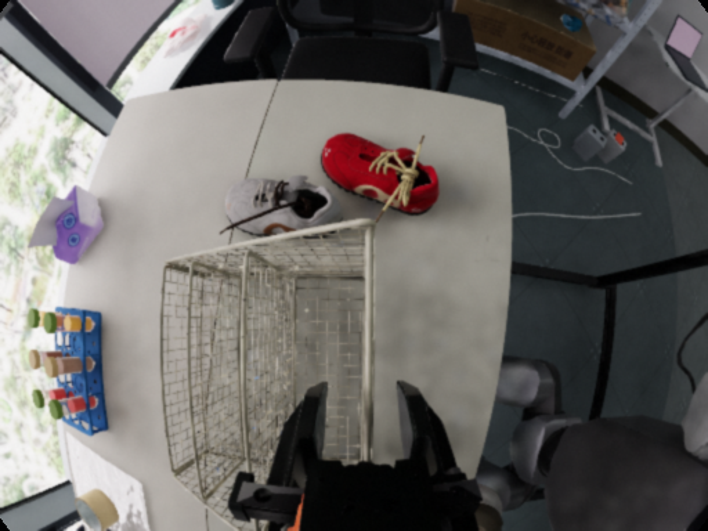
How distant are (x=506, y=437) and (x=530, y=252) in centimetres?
81.3

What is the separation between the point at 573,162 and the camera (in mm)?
1211

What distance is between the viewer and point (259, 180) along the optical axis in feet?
1.252

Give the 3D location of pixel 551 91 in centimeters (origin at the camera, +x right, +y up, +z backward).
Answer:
(116.3, 102.5, -129.1)

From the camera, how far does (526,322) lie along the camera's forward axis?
1101 millimetres

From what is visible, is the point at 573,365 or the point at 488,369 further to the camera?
the point at 573,365

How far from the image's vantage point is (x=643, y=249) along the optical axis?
3.652 feet

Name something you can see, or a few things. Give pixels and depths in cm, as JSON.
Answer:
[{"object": "wire basket", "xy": [242, 358], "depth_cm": 18.6}, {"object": "purple tissue pack", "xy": [65, 237], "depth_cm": 36.6}, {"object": "blue tube rack", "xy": [87, 339], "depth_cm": 38.6}]

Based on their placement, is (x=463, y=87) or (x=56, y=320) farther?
(x=463, y=87)

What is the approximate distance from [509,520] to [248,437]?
62.22 inches

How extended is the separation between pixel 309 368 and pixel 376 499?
324 millimetres

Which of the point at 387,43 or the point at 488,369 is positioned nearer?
the point at 488,369

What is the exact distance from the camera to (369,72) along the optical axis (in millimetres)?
792

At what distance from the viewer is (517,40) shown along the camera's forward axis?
940 mm

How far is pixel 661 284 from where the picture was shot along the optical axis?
1073 mm

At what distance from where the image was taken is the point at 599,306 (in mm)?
1087

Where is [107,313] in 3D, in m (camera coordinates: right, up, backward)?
(-0.434, -0.084, -0.397)

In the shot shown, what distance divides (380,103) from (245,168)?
0.238 metres
